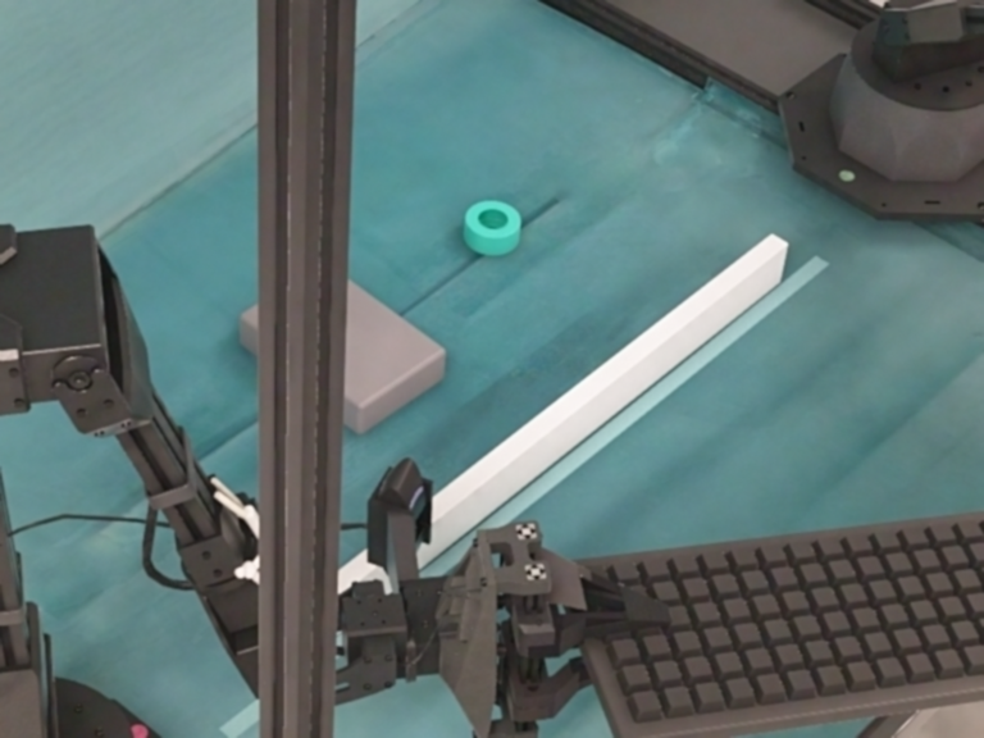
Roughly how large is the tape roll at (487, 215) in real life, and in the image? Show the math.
True size: about 4.2 cm
Edge pixels: (465, 228), (519, 228)
Size in the image = 519 - 465 = 54 px
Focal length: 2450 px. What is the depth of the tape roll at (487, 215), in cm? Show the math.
Distance = focal length * true size / size in the image = 2450 * 4.2 / 54 = 190.6 cm
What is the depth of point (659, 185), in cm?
198.1
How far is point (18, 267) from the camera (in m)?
1.19
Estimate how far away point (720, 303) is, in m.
1.84
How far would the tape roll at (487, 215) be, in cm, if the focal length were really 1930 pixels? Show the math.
Distance = focal length * true size / size in the image = 1930 * 4.2 / 54 = 150.1 cm
